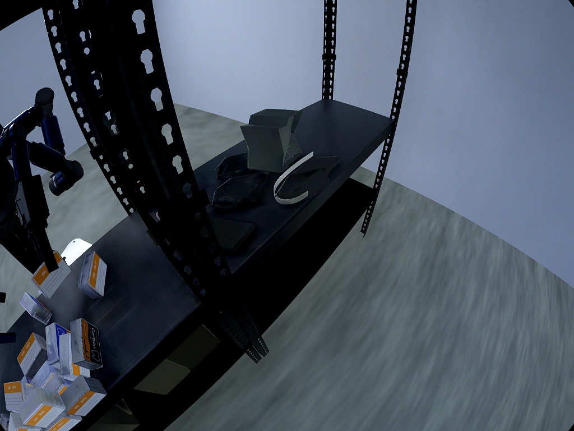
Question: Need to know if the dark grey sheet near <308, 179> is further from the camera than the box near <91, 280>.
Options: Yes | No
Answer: Yes

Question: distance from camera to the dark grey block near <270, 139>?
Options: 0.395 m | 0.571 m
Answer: 0.571 m

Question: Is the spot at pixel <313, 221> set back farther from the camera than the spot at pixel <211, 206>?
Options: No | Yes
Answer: Yes

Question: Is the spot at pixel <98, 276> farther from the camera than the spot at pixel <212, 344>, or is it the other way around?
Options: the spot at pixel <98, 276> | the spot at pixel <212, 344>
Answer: the spot at pixel <212, 344>

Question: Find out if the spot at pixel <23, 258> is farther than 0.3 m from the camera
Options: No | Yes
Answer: Yes

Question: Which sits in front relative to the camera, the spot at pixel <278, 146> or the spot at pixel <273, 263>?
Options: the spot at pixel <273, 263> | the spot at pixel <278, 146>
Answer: the spot at pixel <278, 146>

